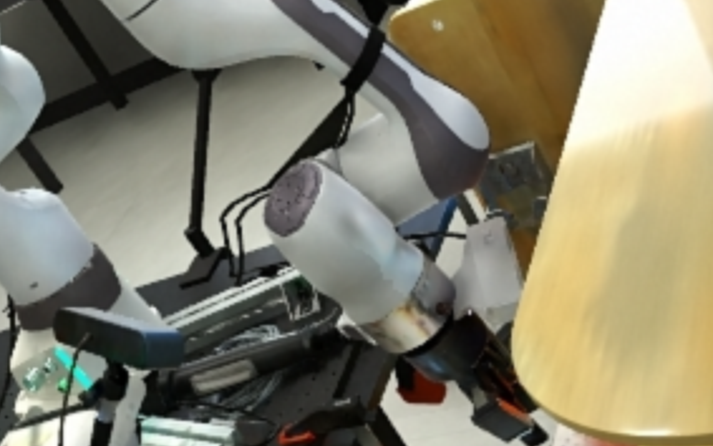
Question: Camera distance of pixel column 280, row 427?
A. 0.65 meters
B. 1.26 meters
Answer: B

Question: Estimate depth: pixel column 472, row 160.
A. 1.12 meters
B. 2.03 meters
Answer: A

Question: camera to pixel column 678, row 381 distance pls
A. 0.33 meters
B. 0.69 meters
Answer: B

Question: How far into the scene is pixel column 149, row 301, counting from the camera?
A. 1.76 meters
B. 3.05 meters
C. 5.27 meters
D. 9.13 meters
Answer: A

